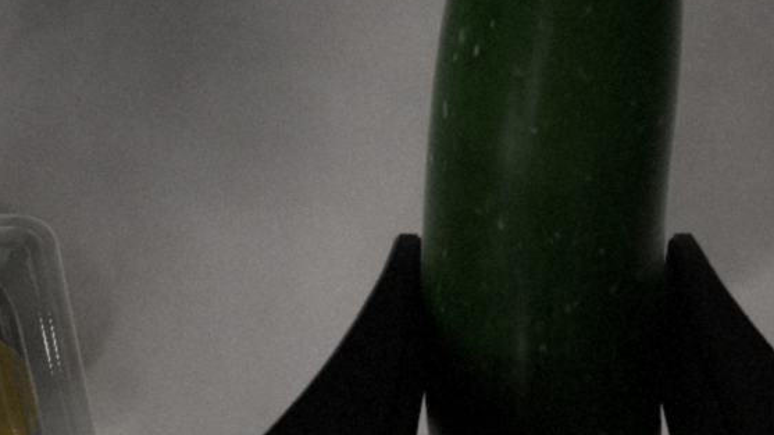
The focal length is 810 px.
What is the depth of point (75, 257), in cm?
23.4
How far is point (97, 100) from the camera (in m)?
0.22
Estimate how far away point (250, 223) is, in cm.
22.9
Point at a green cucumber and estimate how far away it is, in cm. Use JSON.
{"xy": [527, 54], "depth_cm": 10.7}
